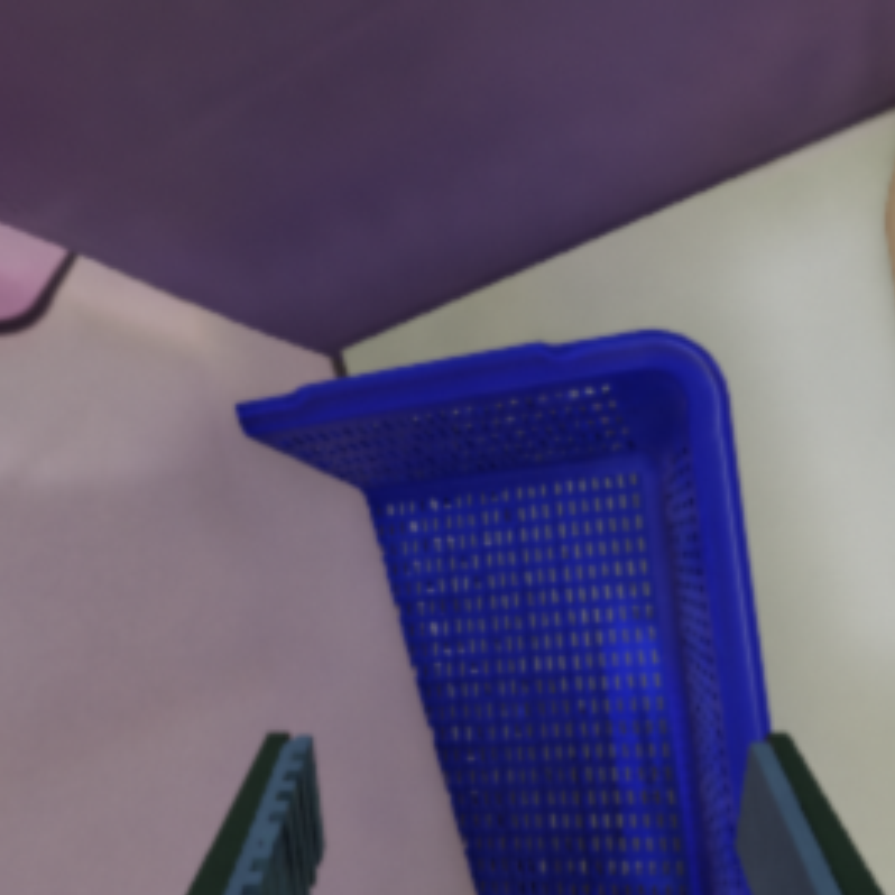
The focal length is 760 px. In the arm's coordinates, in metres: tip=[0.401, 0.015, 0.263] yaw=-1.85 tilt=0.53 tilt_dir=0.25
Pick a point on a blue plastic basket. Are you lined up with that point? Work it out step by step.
Blue plastic basket: at (708, 570)
Going straight down, the gripper lands at: (668, 619)
Gap right in the image ≈ 0.024 m
Gap up in the image ≈ 0.030 m
Image right, in the arm's axes = (cos(yaw), sin(yaw)) = (cos(-1.85), sin(-1.85)) = (-0.276, -0.961)
Image up, in the arm's axes = (-sin(yaw), cos(yaw)) = (0.961, -0.276)
Move = gap right * image right + gap up * image up = 0.024 * (-0.276, -0.961) + 0.030 * (0.961, -0.276) = (0.022, -0.031) m
Goal = tip + move = (0.401, 0.015) + (0.022, -0.031) = (0.423, -0.016) m
Length of the move = sqrt(0.022^2 + (-0.031)^2) = 0.038 m
Lined up (within 0.02 m)? 0.038 >= 0.02, so no
